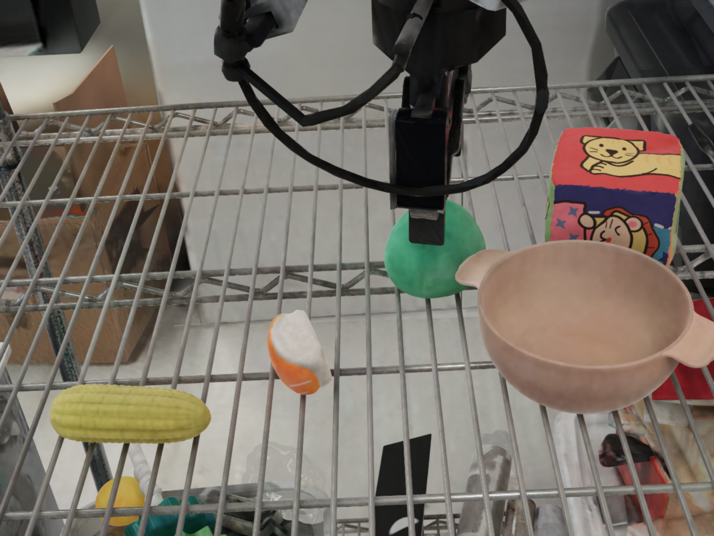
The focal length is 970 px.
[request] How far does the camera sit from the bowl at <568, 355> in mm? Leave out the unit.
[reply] 592
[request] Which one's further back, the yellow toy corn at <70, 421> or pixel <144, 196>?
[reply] pixel <144, 196>
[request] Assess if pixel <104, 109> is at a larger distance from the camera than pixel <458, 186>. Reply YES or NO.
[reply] YES
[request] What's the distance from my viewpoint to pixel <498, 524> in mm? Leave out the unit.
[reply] 1168
